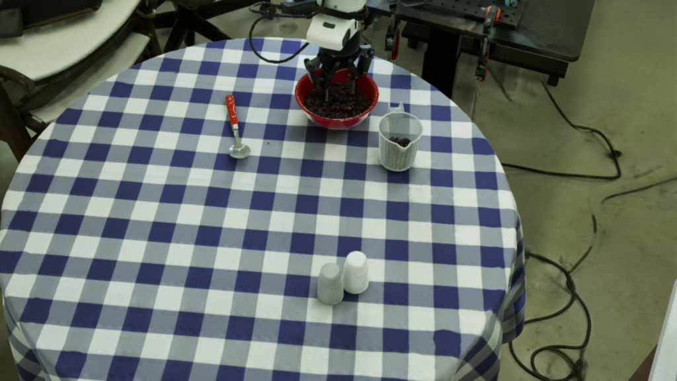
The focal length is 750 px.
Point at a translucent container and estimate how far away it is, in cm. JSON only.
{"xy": [393, 127], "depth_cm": 141.6}
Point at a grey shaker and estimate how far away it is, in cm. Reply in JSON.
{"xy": [330, 292], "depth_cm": 119.1}
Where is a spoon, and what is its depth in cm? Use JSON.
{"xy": [242, 151], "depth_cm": 142.7}
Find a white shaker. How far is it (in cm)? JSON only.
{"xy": [354, 266], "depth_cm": 118.6}
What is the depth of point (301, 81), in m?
1.485
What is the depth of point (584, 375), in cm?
196.0
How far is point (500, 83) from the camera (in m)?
2.699
